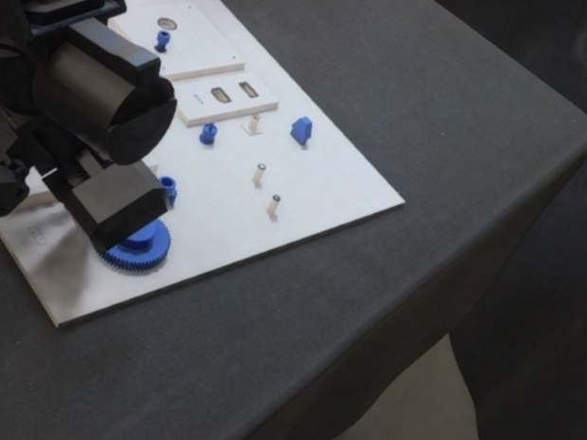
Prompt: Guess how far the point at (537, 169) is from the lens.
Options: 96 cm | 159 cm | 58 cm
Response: 96 cm

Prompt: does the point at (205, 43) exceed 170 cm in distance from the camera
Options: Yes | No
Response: No

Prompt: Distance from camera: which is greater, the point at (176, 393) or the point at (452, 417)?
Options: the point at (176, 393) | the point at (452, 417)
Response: the point at (452, 417)

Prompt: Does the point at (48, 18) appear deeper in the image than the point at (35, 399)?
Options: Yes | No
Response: No

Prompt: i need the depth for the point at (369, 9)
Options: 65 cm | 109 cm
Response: 109 cm

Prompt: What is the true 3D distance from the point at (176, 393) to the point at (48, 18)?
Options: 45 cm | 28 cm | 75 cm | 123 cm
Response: 28 cm

